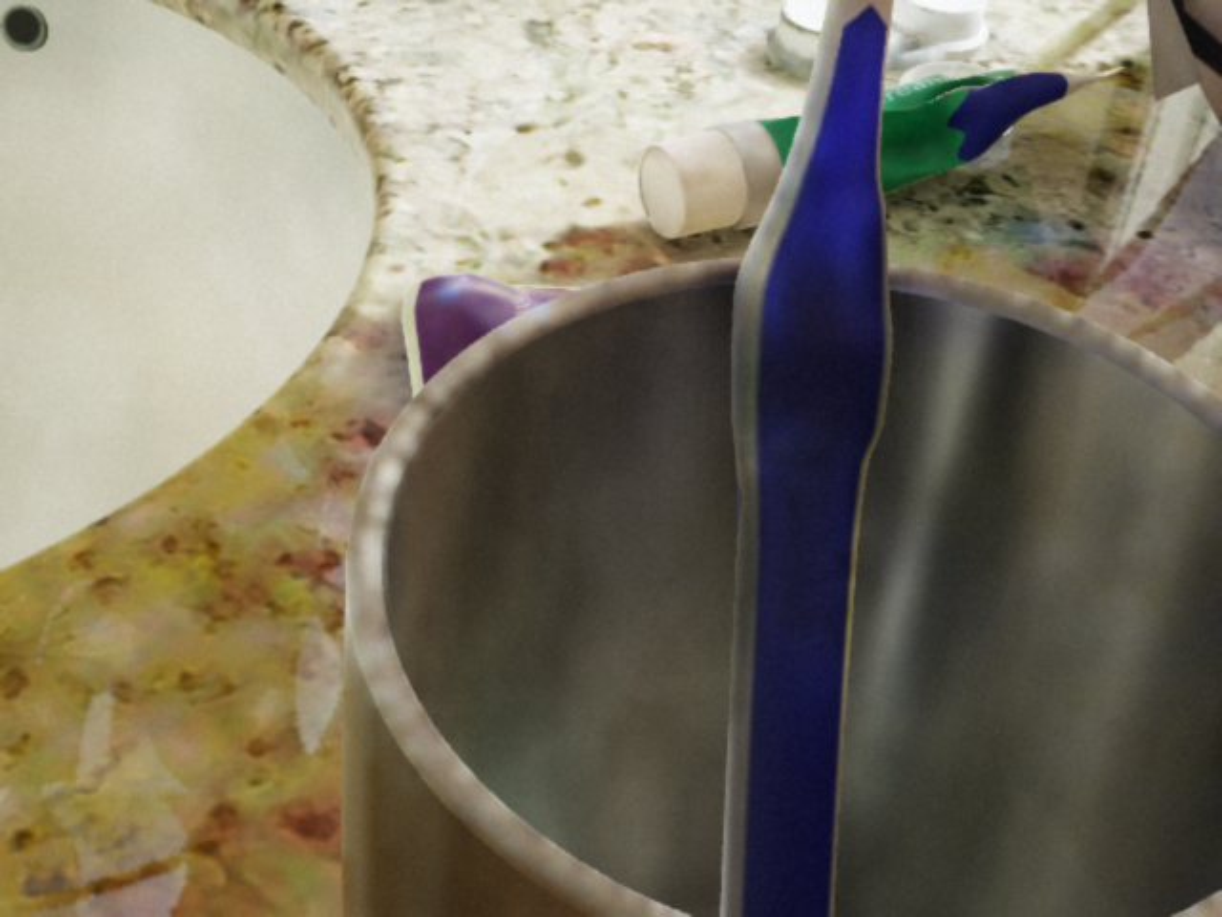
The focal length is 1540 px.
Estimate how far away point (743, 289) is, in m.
0.14
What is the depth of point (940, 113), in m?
0.36
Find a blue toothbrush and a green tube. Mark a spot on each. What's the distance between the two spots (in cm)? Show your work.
Blue toothbrush: at (821, 402), depth: about 13.9 cm
Green tube: at (972, 111), depth: about 36.1 cm
Gap across the image: about 10.1 cm
Depth gap = 36.1 - 13.9 = 22.2 cm
Straight-line distance = sqrt(gap across the image^2 + depth gap^2) = sqrt(10.1^2 + 22.2^2) = 24.4 cm
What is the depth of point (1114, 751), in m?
0.17
